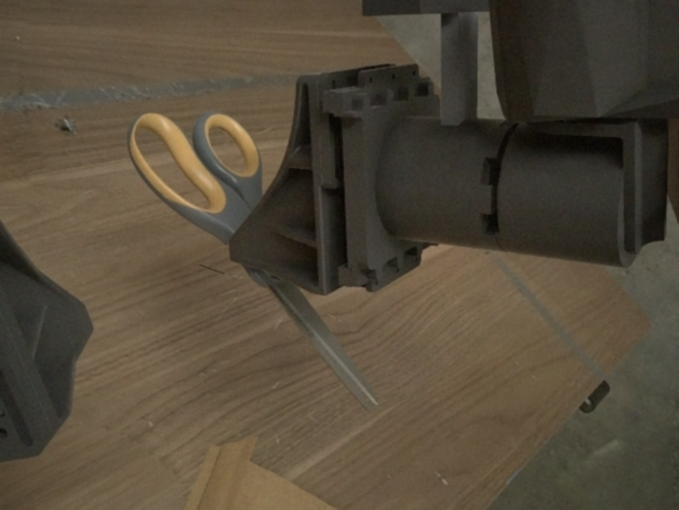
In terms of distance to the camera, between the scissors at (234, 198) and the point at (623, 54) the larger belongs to the scissors at (234, 198).
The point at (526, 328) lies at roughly 81.3 centimeters from the camera.
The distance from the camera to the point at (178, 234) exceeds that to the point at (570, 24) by 36.0 centimeters.
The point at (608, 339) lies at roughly 90.0 centimeters from the camera.
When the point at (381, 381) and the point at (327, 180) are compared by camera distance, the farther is the point at (381, 381).
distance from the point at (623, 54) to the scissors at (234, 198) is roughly 22.9 centimeters
